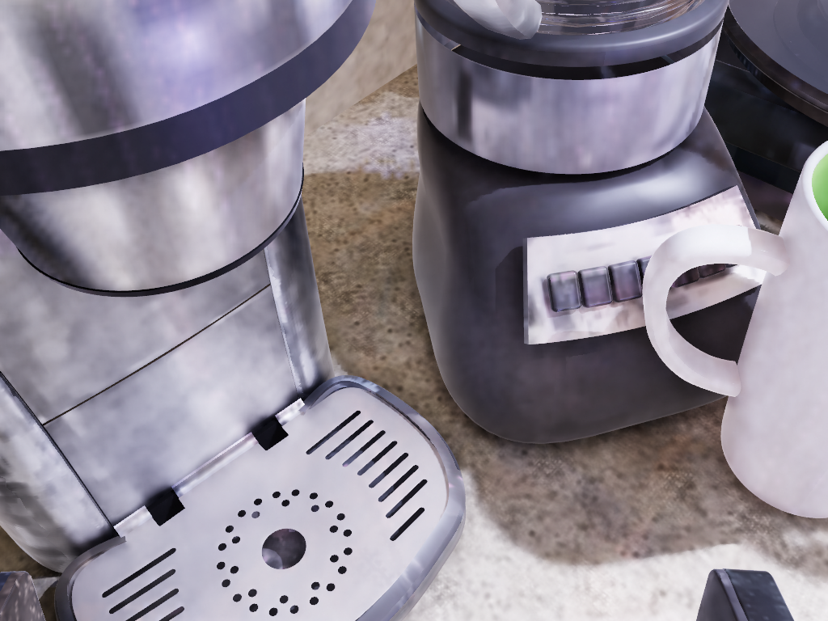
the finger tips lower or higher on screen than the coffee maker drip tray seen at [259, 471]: lower
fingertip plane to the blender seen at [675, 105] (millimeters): 241
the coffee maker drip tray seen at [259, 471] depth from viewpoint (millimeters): 349
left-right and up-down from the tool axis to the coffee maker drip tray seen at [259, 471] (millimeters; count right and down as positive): -61, 143
